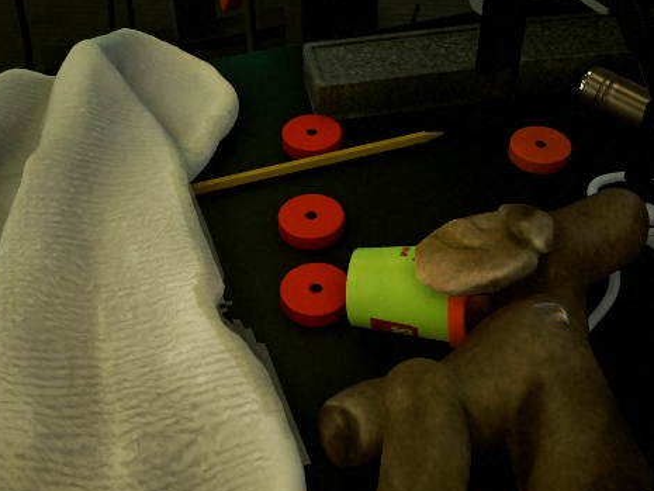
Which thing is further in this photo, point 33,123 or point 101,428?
point 33,123

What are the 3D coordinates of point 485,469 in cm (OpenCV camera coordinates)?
(6.8, 9.5, 37.4)

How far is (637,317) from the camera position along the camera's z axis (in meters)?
0.433

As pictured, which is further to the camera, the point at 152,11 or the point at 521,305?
the point at 152,11

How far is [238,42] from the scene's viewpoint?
1.785 meters

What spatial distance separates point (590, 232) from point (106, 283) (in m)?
0.226

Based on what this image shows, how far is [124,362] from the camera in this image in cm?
38.9

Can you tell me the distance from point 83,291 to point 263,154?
0.522 feet

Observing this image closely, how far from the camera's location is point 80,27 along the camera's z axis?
6.628ft

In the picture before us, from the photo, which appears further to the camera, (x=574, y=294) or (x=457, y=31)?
(x=457, y=31)

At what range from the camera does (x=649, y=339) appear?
423mm

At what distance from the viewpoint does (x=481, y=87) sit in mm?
550

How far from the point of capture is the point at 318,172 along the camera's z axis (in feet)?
1.689

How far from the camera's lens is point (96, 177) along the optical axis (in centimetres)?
45.3

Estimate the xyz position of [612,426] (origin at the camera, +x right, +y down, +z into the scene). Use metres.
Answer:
(0.110, 0.070, 0.339)

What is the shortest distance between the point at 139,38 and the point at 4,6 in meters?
1.702

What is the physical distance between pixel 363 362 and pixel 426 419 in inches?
3.50
